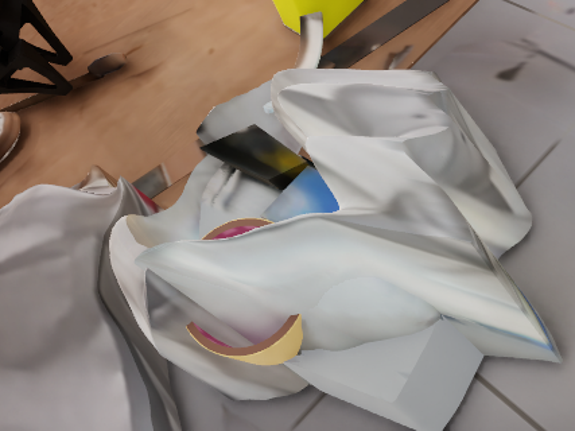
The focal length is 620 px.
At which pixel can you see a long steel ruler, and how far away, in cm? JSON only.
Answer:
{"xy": [406, 14], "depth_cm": 56.6}

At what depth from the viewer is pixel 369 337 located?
376 millimetres

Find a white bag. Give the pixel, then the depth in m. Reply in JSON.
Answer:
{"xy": [403, 197], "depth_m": 0.325}

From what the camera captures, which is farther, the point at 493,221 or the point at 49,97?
the point at 49,97

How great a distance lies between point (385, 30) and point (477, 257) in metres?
0.320

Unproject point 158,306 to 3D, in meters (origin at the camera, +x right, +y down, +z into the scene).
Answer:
(-0.076, 0.054, 0.370)

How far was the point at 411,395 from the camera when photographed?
368mm

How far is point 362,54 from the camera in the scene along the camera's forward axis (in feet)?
1.839

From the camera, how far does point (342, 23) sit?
587mm

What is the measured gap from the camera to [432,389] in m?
0.379

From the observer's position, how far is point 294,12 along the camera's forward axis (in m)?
0.566

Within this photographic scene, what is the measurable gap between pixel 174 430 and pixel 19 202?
0.732 ft

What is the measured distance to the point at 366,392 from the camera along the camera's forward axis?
367mm

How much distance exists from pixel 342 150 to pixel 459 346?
0.148 m

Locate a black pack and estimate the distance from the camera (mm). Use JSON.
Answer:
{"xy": [265, 160], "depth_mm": 447}

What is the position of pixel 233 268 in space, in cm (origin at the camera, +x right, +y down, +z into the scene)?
(-2.9, 2.9, 33.7)

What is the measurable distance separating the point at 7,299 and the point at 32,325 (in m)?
0.032

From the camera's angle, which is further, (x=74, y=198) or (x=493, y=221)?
(x=74, y=198)

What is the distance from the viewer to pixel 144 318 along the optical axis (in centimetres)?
38.8

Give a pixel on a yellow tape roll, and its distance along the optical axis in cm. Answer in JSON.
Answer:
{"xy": [286, 349], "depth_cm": 37.8}

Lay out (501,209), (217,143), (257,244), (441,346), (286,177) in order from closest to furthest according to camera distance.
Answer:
1. (257,244)
2. (441,346)
3. (501,209)
4. (286,177)
5. (217,143)
